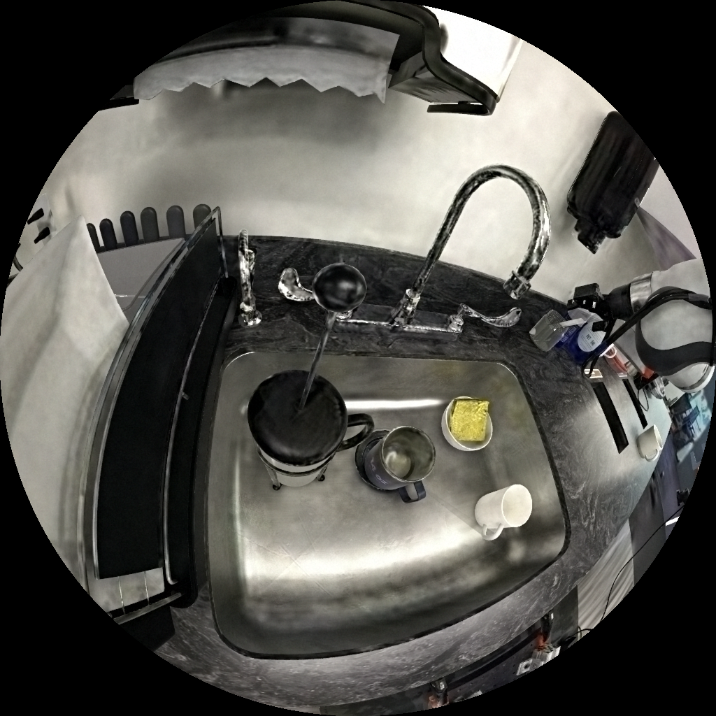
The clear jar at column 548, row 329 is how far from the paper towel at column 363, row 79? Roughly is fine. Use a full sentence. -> The distance separating the paper towel at column 363, row 79 and the clear jar at column 548, row 329 is roughly 59 cm.
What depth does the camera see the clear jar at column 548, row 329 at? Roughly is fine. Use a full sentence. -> The picture puts the clear jar at column 548, row 329 at a depth of 46 cm.
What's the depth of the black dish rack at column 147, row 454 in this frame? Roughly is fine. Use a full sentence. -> Judging by eye, the black dish rack at column 147, row 454 is 12 cm from the camera.
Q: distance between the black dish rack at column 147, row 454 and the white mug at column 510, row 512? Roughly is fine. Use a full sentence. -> The segment joining the black dish rack at column 147, row 454 and the white mug at column 510, row 512 has a length of 55 cm.
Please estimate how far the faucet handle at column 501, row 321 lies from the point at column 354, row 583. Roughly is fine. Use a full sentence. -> The vector from the faucet handle at column 501, row 321 to the point at column 354, row 583 has a length of 50 cm.
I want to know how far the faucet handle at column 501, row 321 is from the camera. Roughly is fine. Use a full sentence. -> The distance from the camera to the faucet handle at column 501, row 321 is 38 cm.
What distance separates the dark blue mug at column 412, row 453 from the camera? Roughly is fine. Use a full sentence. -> In camera coordinates, the dark blue mug at column 412, row 453 has a depth of 40 cm.
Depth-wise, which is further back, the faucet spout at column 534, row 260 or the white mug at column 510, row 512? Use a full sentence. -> Between the faucet spout at column 534, row 260 and the white mug at column 510, row 512, the greater distance from the camera belongs to the white mug.
